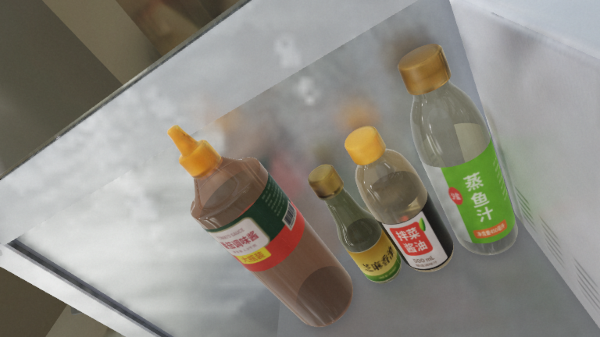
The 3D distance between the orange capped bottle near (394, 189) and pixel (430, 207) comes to 6 centimeters.
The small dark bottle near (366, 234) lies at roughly 33 centimeters from the camera.
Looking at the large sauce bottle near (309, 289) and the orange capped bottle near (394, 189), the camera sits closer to the orange capped bottle.
